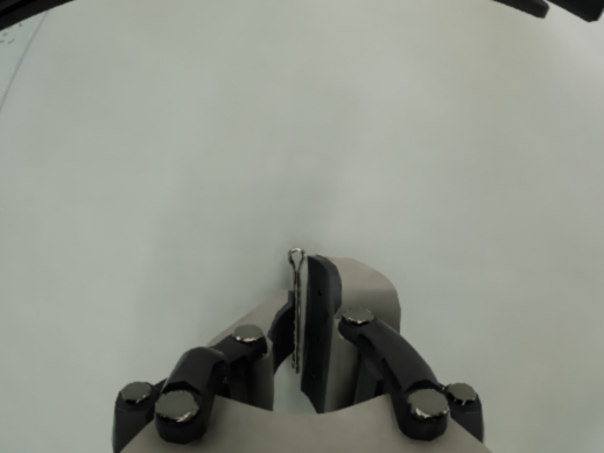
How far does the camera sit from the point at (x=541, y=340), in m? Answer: I'd say 0.143 m.
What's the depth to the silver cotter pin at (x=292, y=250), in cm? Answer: It's about 13.1 cm away.
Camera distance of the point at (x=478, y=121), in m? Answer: It's about 0.148 m away.
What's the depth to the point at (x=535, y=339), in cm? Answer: Roughly 14.3 cm from the viewpoint.
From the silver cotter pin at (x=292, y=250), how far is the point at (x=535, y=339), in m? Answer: My estimate is 0.148 m.
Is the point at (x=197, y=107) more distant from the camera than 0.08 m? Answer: Yes
